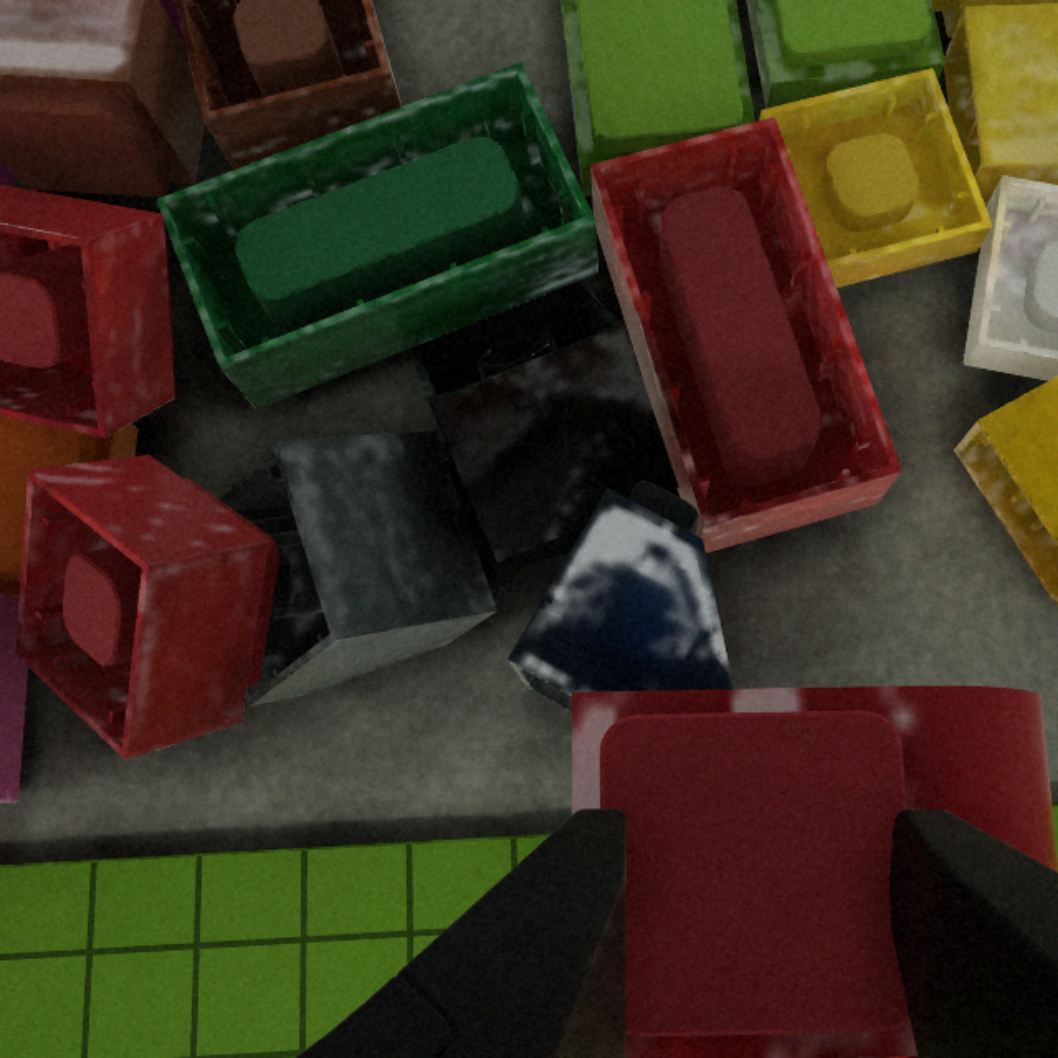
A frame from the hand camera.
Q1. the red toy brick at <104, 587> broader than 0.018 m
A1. Yes.

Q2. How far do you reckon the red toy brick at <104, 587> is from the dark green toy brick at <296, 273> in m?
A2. 0.058

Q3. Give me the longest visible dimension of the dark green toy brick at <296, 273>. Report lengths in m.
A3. 0.065

